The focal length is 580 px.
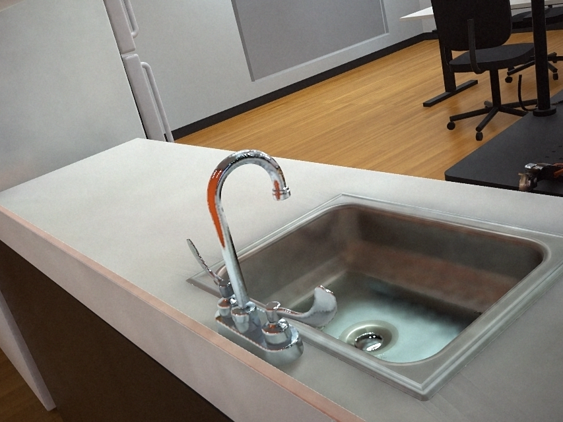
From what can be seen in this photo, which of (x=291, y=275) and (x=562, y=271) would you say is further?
(x=291, y=275)

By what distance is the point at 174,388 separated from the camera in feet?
2.438

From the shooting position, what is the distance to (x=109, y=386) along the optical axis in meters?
1.091

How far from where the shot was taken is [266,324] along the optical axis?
0.695 m

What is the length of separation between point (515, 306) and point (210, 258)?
0.509 m

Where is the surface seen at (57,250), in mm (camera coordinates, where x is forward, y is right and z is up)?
(945, -363, -65)

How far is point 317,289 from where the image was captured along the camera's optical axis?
0.616m

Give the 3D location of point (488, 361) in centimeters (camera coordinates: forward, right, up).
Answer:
(61.4, 21.6, -15.8)

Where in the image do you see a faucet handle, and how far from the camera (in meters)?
(327, 311), 0.620 meters

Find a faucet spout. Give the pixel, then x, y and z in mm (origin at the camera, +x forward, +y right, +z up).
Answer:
(259, 156), at (682, -25, 64)

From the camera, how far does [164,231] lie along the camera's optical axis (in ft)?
3.858

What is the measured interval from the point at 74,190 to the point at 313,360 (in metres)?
1.157

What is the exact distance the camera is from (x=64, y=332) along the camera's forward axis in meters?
1.232

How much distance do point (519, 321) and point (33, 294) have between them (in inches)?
42.86

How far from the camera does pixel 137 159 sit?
70.23 inches

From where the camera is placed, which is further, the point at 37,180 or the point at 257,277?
the point at 37,180

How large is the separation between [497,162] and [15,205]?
1269 mm

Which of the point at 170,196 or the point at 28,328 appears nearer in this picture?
the point at 170,196

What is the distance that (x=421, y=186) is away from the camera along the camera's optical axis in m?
1.079
